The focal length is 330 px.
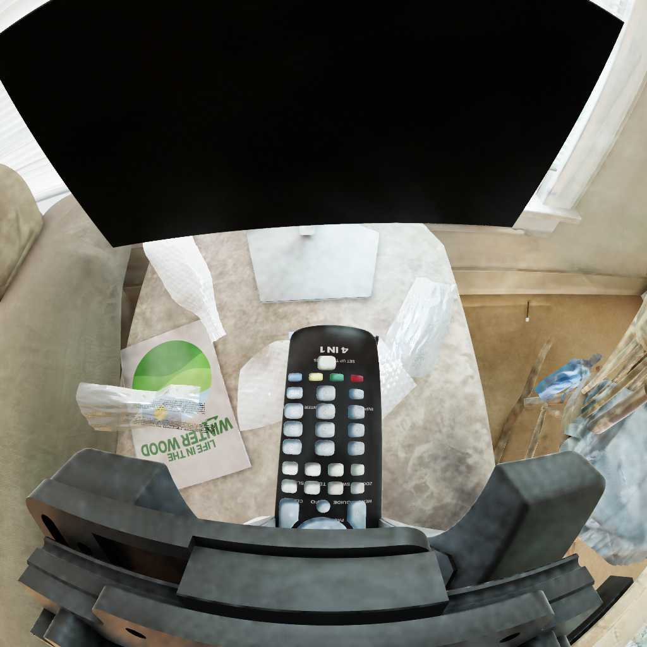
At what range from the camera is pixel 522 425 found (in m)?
0.91

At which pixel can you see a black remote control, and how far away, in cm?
(319, 370), 14.9 cm

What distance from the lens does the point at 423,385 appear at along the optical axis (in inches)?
16.70

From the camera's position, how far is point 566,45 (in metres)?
0.17

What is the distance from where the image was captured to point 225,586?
26 millimetres

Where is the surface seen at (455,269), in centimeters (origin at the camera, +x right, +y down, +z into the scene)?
(44.5, -18.2, 102.7)

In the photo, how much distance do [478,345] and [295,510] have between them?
108.9 cm

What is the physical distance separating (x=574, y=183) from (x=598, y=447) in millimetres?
644

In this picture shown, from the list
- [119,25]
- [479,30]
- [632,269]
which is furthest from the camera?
[632,269]

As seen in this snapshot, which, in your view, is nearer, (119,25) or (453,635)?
(453,635)

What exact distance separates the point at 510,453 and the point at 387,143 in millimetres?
986

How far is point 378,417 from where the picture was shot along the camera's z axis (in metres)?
0.14

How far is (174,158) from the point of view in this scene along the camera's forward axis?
0.971 feet

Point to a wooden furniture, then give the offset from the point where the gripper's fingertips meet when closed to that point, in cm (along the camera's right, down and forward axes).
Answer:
(569, 416), offset (53.3, 10.5, 41.3)

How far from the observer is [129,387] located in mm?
414

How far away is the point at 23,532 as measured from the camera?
201 mm

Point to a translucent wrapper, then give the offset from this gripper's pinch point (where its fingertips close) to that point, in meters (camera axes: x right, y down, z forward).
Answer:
(417, 320), offset (0.131, -0.100, 0.311)

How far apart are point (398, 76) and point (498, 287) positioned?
1.07 meters

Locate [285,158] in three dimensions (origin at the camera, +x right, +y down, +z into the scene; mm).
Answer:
(-41, -177, 318)

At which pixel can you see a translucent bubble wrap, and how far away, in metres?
(187, 281), 0.459 metres

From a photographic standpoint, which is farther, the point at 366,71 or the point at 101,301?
the point at 101,301
